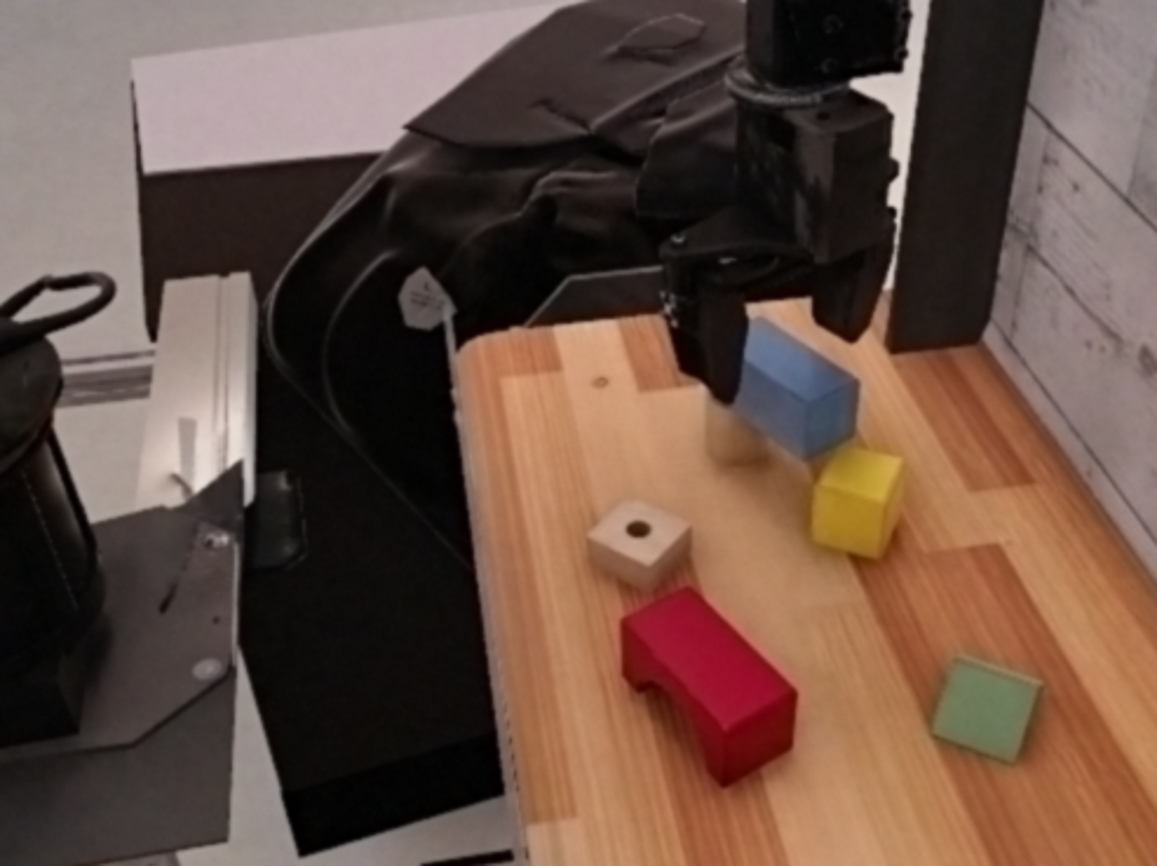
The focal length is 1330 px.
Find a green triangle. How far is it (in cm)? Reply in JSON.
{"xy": [1007, 709], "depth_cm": 43.7}
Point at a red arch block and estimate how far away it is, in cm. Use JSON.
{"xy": [740, 738], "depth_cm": 41.6}
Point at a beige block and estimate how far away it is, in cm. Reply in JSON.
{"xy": [662, 538], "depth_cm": 50.3}
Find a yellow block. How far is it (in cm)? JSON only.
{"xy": [871, 479], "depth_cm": 50.5}
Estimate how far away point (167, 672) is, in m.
0.442
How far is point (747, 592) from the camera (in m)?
0.500
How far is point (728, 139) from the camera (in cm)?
77.3
